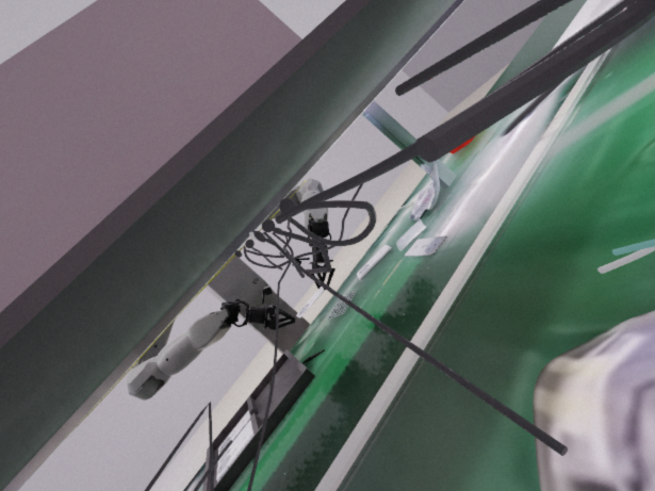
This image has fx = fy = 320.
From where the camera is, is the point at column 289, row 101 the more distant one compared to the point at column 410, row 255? No.
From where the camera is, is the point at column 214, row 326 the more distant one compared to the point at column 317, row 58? Yes.
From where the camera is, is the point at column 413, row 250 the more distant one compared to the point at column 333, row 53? Yes.
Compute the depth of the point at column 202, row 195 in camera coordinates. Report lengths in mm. 292 millimeters.
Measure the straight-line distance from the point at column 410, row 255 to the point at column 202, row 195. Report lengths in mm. 853 millimeters.
